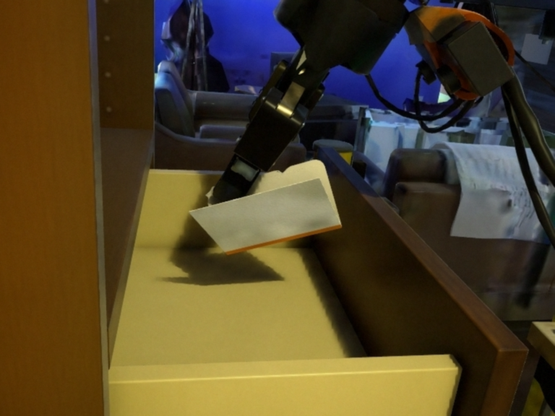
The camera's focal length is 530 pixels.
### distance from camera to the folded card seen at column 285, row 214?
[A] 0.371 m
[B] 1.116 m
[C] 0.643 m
[A]

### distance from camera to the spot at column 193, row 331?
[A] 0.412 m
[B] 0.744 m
[A]

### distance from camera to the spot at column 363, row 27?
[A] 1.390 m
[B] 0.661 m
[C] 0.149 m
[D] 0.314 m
[D]

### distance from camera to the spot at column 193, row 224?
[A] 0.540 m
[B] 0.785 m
[A]

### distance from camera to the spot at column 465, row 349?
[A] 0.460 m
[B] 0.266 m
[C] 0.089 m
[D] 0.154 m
[B]

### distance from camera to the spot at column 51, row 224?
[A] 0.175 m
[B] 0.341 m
[A]

